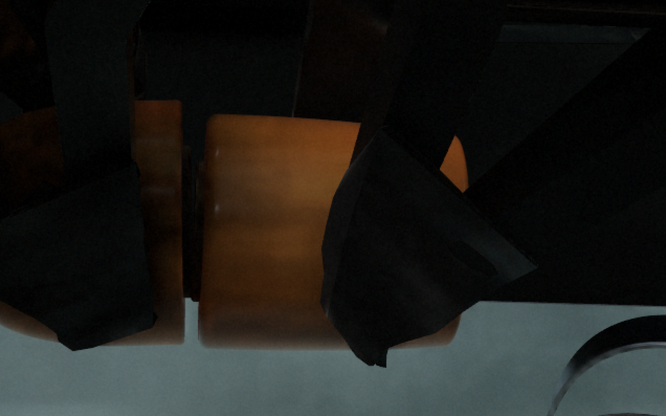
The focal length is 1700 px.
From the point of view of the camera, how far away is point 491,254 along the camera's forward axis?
0.740 ft

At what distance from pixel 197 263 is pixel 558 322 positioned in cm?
23.6

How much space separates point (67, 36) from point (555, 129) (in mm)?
65

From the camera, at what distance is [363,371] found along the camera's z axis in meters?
0.45

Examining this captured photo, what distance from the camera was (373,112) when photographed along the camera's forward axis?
0.22 meters

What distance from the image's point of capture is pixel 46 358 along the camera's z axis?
445 millimetres

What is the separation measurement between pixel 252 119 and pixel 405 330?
4.8 centimetres

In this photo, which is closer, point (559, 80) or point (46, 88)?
point (46, 88)

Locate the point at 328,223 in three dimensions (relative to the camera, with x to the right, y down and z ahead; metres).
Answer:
(-0.001, 0.002, 0.233)

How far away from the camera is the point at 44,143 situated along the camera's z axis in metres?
0.26

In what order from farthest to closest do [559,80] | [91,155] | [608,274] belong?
[559,80] → [608,274] → [91,155]

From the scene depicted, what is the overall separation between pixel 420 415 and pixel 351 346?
0.20 metres

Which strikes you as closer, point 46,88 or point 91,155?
point 91,155

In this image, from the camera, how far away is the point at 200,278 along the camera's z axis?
261 mm

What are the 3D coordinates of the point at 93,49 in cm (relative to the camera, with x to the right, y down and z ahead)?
(-2.9, -1.9, 21.0)

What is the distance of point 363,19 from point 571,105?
0.229 feet

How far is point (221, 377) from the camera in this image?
0.44m

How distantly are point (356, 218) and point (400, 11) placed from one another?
2.8 cm

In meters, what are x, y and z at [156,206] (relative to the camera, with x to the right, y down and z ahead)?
(-0.026, 0.000, 0.250)

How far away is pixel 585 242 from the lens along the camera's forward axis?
53.0 cm

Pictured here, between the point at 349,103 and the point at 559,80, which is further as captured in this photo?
the point at 559,80

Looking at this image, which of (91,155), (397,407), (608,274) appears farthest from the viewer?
(608,274)

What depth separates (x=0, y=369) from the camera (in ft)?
1.44
